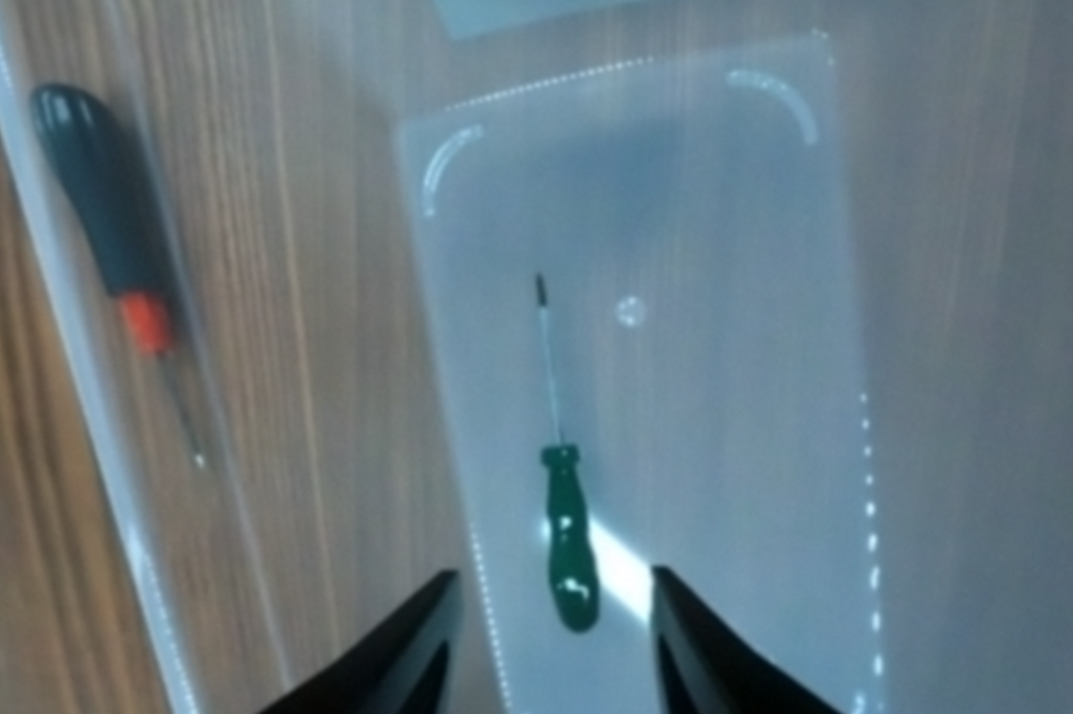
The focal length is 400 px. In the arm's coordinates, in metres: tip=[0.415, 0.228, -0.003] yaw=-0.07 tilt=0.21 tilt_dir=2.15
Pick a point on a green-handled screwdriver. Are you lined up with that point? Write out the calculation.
Green-handled screwdriver: at (566, 523)
Spot straight below the gripper: (580, 491)
Offset right in the image ≈ -0.005 m
Offset up in the image ≈ -0.010 m
Image right, in the arm's axes = (cos(yaw), sin(yaw)) = (cos(-0.07), sin(-0.07)) = (0.998, -0.070)
Image up, in the arm's axes = (-sin(yaw), cos(yaw)) = (0.070, 0.998)
Move = offset right × image right + offset up × image up = -0.005 × (0.998, -0.070) + (-0.010) × (0.070, 0.998) = (-0.006, -0.010) m
Target = tip + move = (0.415, 0.228) + (-0.006, -0.010) = (0.409, 0.218) m
Distance to move = √((-0.006)² + (-0.010)²) = 0.012 m
Lined up (within 0.02 m)? 0.012 < 0.02, so yes
